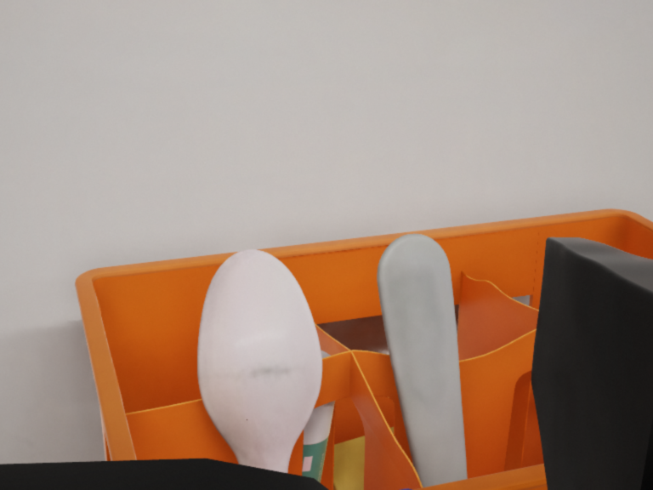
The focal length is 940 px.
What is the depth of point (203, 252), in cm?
34.1
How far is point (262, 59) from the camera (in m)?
0.320
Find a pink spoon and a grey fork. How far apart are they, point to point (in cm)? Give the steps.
Pink spoon: pixel (248, 307), depth ≈ 24.0 cm
Grey fork: pixel (419, 284), depth ≈ 24.9 cm
Difference in the image plane ≈ 4.5 cm
Depth difference = 24.9 - 24.0 = 0.9 cm
Straight-line distance = √(difference in the image plane² + depth difference²) = √(4.5² + 0.9²) = 4.6 cm
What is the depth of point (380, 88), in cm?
33.6
